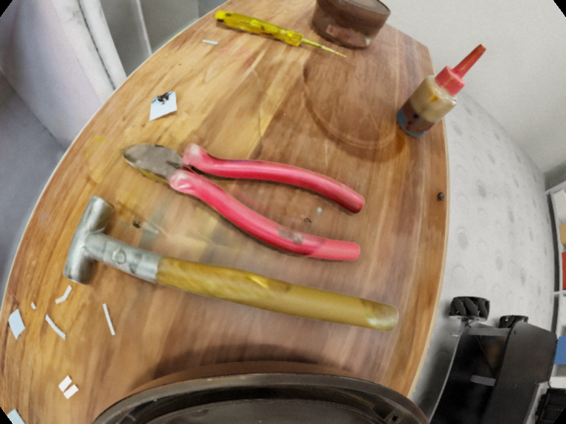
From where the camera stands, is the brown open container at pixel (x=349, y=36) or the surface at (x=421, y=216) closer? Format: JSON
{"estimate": "surface at (x=421, y=216)"}
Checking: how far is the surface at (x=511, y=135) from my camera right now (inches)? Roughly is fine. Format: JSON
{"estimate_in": 49}
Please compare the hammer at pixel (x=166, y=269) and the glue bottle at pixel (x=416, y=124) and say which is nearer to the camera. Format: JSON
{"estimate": "hammer"}
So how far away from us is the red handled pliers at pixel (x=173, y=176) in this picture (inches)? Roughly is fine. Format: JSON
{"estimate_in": 5}
